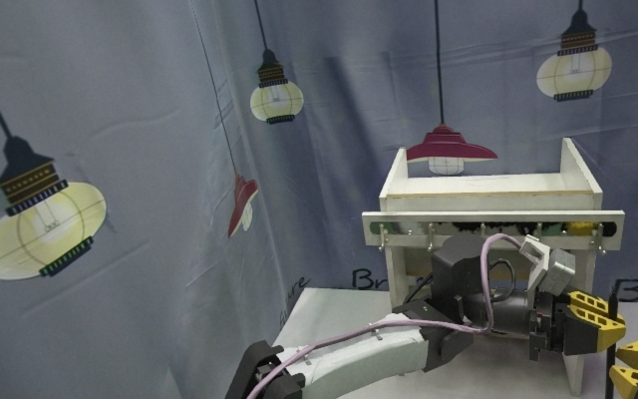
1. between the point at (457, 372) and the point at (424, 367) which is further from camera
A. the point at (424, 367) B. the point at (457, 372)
B
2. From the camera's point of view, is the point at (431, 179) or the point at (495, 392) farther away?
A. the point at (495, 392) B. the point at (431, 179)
B
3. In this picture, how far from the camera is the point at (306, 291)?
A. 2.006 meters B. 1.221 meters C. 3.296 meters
B
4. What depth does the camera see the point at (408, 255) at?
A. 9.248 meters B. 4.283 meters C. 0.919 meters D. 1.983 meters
C
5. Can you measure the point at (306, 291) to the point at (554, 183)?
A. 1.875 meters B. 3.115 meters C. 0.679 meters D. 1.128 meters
C
